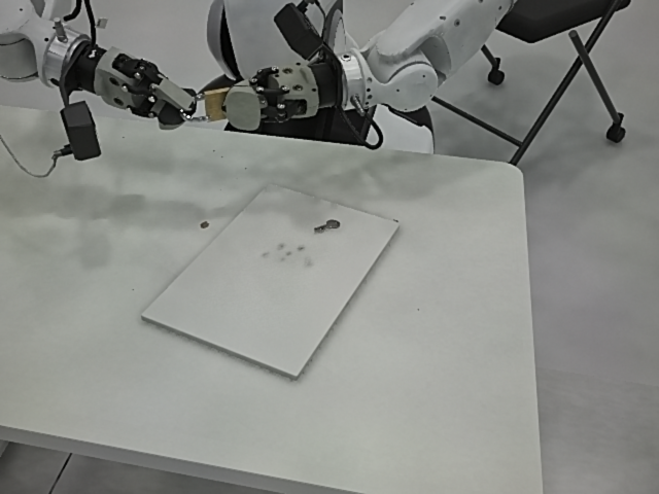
the brass lock located at (209, 98) distance from lens (mm) ... 939
distance camera to the chair located at (544, 13) (mm) ... 1907
the white board located at (258, 304) z-depth (mm) ... 870
direct distance the brass lock located at (209, 98)–the white board located at (258, 304) (mm) ... 270
the surface at (563, 309) depth (mm) ... 1788
foreground pick, the surface at (542, 167) vs the surface at (267, 159) ... surface at (267, 159)
depth to the surface at (122, 303) (mm) ... 877
depth to the surface at (397, 303) (mm) ... 892
